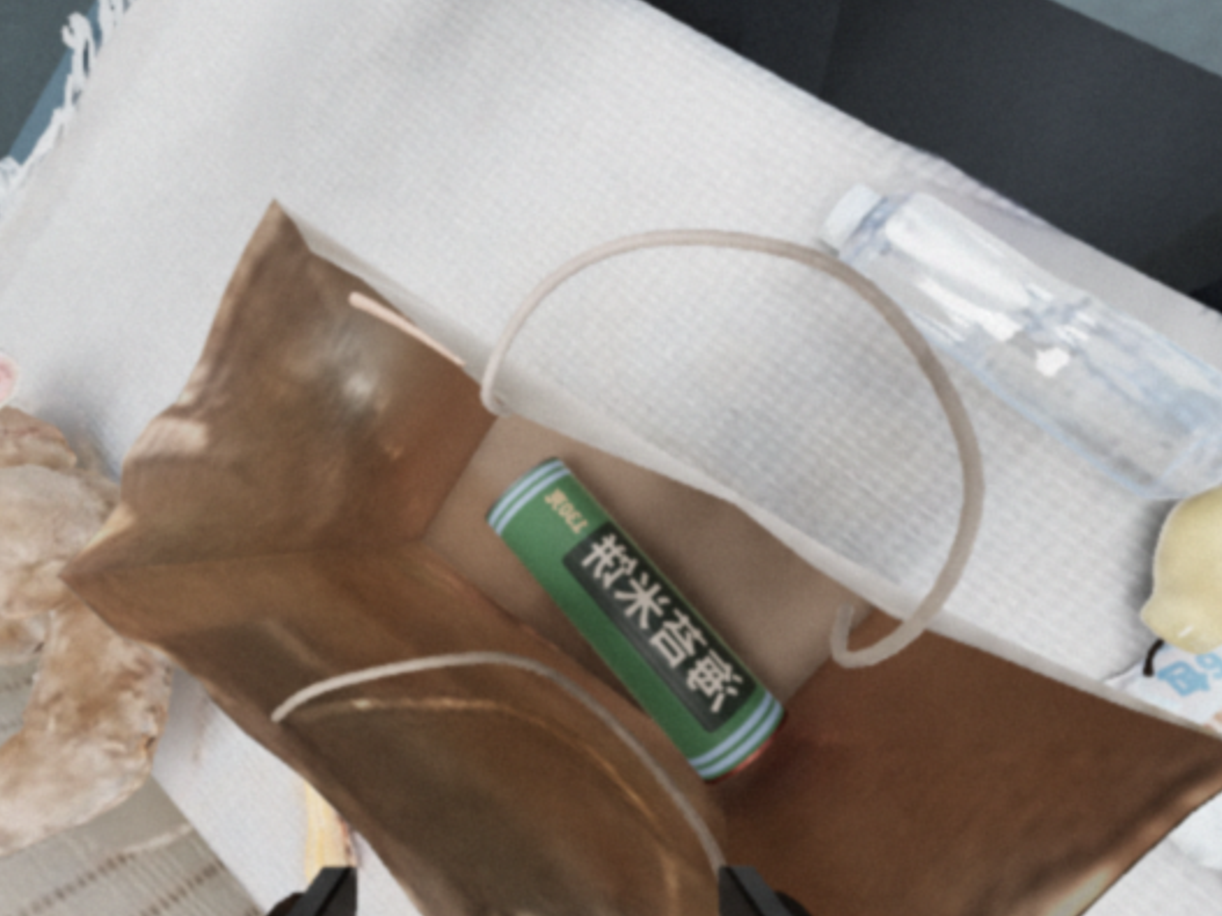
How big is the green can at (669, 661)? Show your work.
Actual span: about 20.5 cm
Endpoints: (510, 486), (755, 756)
Span in pixels = sqrt((755 - 510)^2 + (756 - 486)^2) = 365 px
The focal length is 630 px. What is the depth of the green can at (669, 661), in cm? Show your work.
Distance = focal length * actual span / span in pixels = 630 * 20.5 / 365 = 35.4 cm
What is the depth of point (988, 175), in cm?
88.4
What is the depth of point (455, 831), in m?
0.206
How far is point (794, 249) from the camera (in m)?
0.125
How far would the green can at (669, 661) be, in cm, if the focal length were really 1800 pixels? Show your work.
Distance = focal length * actual span / span in pixels = 1800 * 20.5 / 365 = 101.1 cm
